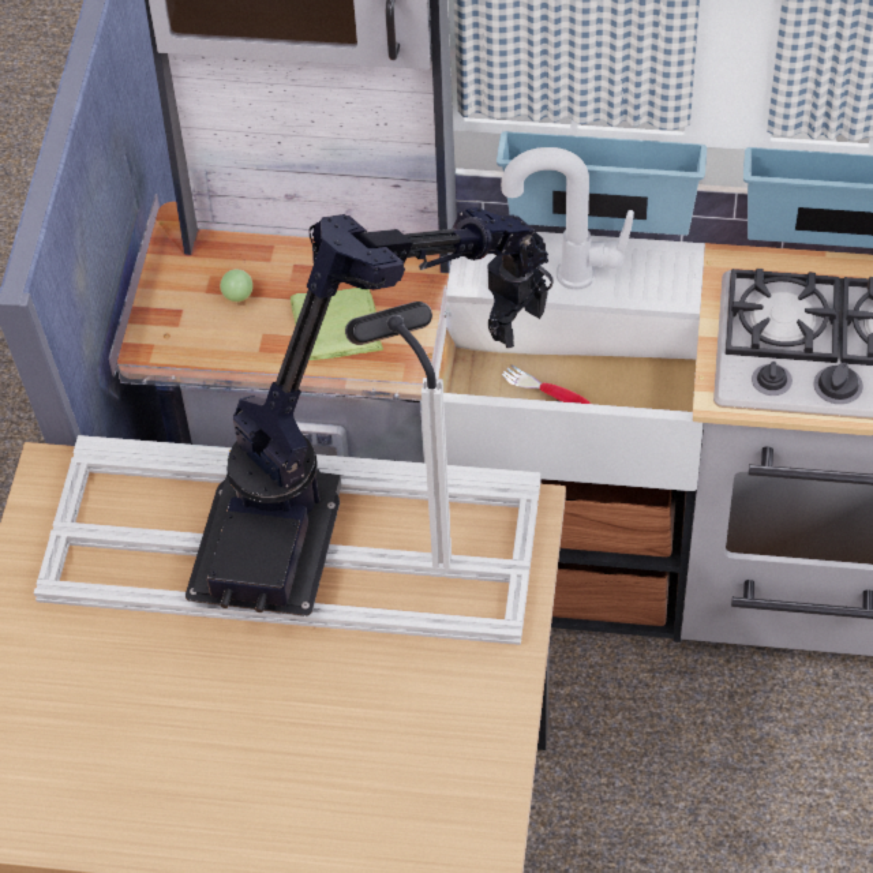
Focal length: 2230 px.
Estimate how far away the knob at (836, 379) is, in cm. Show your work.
Physical span ≈ 4.7 cm
Endpoints: (826, 368), (851, 396)
Span in the image = √((851 - 826)² + (396 - 368)²) = 38 px
Distance from the camera = focal length · physical span / span in the image = 2230 · 4.7 / 38 = 275.8 cm
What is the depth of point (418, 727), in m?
2.453
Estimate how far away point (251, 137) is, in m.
2.758
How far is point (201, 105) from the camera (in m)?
2.727
